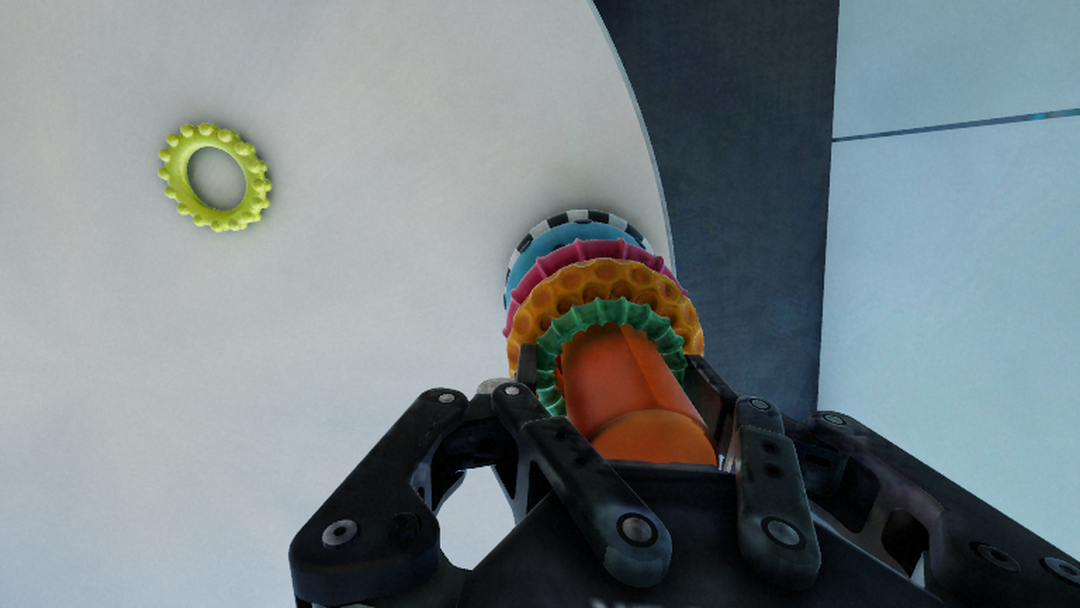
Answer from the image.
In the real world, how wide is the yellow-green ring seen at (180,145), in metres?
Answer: The yellow-green ring seen at (180,145) has a width of 0.063 m.
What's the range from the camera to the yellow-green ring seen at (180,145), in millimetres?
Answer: Relative to the camera, the yellow-green ring seen at (180,145) sits at a depth of 255 mm.
